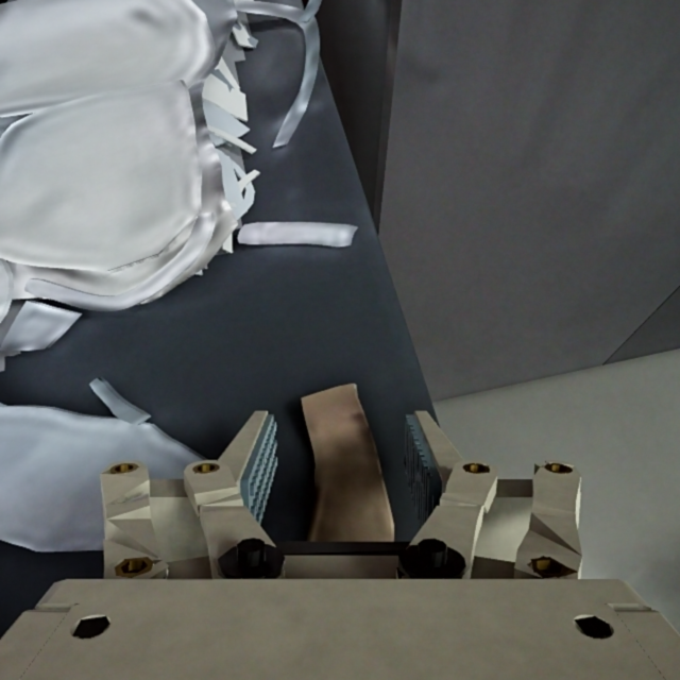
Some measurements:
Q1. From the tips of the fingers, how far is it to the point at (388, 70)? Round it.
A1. About 0.31 metres.

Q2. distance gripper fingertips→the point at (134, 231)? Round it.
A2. About 0.11 metres.

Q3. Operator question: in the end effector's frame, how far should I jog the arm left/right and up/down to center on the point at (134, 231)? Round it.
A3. Left by 0.08 metres, up by 0.07 metres.

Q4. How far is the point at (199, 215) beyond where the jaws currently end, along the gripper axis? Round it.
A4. About 0.06 metres.

